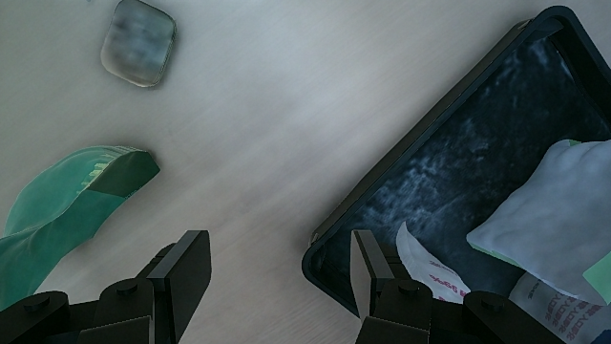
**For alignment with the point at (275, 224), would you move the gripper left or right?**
left

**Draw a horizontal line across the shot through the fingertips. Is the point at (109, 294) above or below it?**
below

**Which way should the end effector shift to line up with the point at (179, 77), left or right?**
left

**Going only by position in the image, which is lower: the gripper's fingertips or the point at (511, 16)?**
the gripper's fingertips

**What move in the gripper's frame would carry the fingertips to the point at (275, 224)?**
left: 1.6 cm, down: 5.0 cm, forward: 15.7 cm

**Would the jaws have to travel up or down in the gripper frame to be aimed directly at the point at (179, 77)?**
up

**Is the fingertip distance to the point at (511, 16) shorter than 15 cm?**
no

